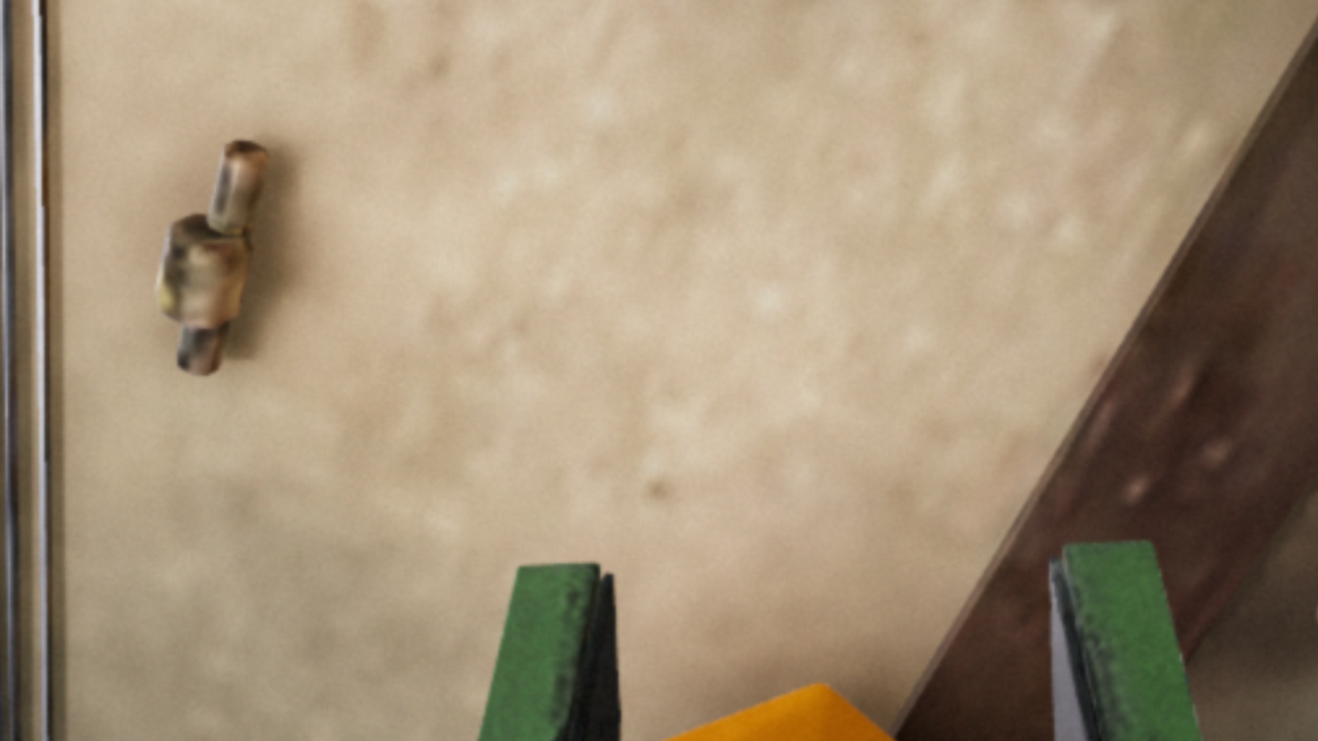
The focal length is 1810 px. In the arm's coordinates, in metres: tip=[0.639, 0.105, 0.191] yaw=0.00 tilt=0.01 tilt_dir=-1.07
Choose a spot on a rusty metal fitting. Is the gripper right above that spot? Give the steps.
Rusty metal fitting: pixel (215, 241)
Spot straight below the gripper: (817, 127)
Error right in the picture ≈ -0.091 m
Error up in the picture ≈ -0.010 m
Picture right, in the arm's axes = (cos(yaw), sin(yaw)) = (cos(0.00), sin(0.00)) = (1.000, 0.000)
Picture up, in the arm's axes = (-sin(yaw), cos(yaw)) = (0.000, 1.000)
Move = error right × picture right + error up × picture up = -0.091 × (1.000, 0.000) + (-0.010) × (0.000, 1.000) = (-0.091, -0.010) m
New position = tip + move = (0.639, 0.105) + (-0.091, -0.010) = (0.548, 0.095) m
Distance to move = √((-0.091)² + (-0.010)²) = 0.092 m
Lined up (within 0.02 m)? 0.092 ≥ 0.02, so no
